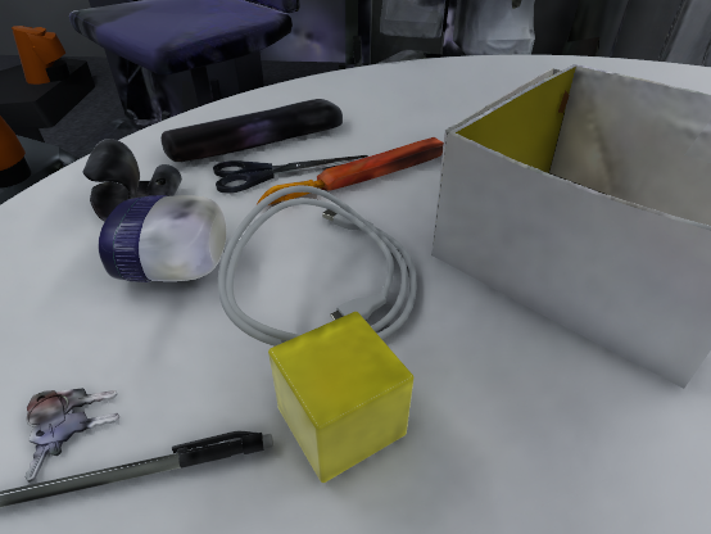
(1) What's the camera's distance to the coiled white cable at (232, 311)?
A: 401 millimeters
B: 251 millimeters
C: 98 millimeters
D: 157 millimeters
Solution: B: 251 millimeters
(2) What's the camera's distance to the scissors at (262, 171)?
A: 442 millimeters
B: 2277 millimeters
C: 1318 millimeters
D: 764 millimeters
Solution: A: 442 millimeters
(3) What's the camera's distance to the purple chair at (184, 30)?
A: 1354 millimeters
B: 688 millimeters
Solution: A: 1354 millimeters
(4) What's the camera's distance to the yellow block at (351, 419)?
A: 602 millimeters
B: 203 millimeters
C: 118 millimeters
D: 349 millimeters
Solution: B: 203 millimeters
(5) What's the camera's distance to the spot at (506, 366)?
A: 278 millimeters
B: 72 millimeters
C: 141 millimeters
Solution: A: 278 millimeters
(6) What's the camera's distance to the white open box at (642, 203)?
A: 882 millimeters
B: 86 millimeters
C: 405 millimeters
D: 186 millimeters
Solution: C: 405 millimeters
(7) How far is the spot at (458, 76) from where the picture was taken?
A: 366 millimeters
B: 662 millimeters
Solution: B: 662 millimeters
